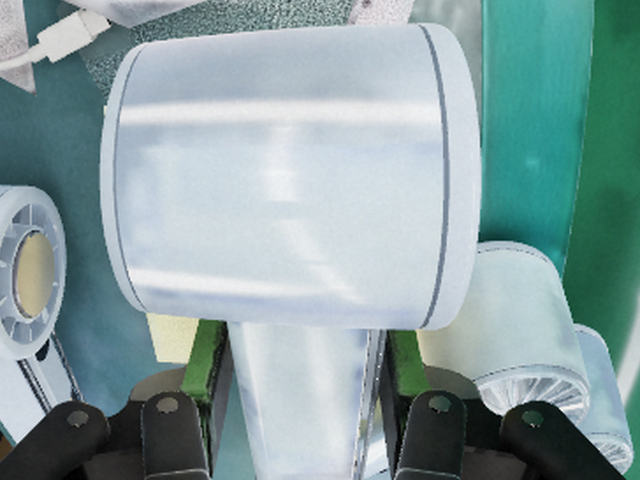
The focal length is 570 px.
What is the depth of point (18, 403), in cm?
20.9
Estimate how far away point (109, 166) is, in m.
0.086
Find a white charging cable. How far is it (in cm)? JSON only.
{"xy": [9, 62], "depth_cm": 16.9}
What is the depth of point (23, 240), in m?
0.172
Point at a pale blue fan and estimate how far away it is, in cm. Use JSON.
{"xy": [289, 171], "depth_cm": 8.3}
